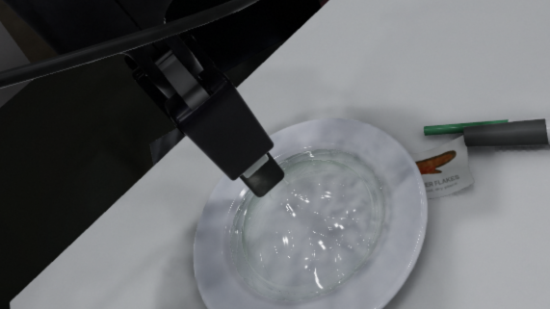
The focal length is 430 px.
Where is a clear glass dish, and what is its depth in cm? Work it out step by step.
Location: (274, 254)
Endpoints: (245, 282), (371, 168)
Apparent size = √((371 - 245)² + (282 - 168)²) = 170 px
Real size ≈ 12.0 cm
Distance from the camera = focal length · real size / apparent size = 430 · 12.0 / 170 = 30.4 cm
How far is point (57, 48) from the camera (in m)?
0.189
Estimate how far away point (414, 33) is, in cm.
41.2
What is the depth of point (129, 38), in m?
0.131
